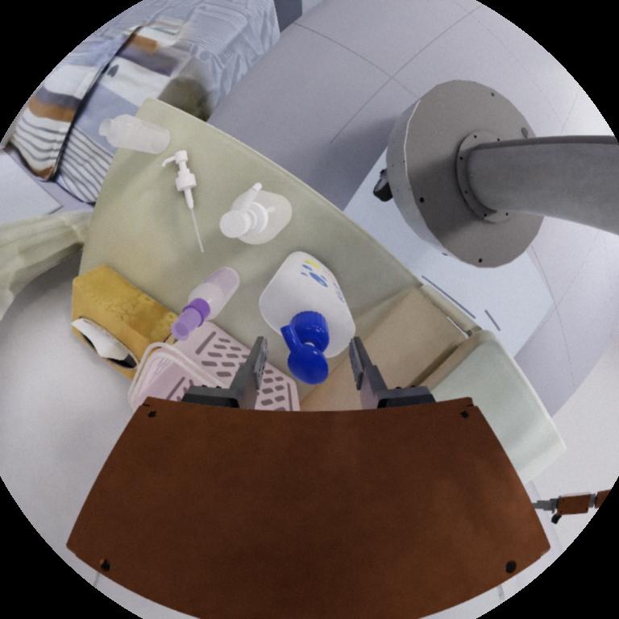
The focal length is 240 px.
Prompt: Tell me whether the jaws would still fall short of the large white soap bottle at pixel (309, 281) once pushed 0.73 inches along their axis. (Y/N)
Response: Y.

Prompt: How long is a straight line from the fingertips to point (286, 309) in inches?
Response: Approximately 1.4 inches.

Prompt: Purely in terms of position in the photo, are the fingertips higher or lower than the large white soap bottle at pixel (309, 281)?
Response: Lower.

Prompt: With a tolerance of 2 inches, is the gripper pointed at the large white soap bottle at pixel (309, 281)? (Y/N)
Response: Y.

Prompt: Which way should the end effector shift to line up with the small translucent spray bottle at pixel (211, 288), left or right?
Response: Left.

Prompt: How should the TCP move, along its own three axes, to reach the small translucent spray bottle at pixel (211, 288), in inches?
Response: Left: 4.0 inches, up: 0.7 inches and forward: 3.1 inches.

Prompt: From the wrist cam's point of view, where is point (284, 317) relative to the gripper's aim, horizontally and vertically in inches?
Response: Left: 0.8 inches and up: 0.5 inches.

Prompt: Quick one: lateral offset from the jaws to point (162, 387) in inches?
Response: Left: 9.3 inches.

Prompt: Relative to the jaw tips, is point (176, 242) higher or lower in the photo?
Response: Higher.

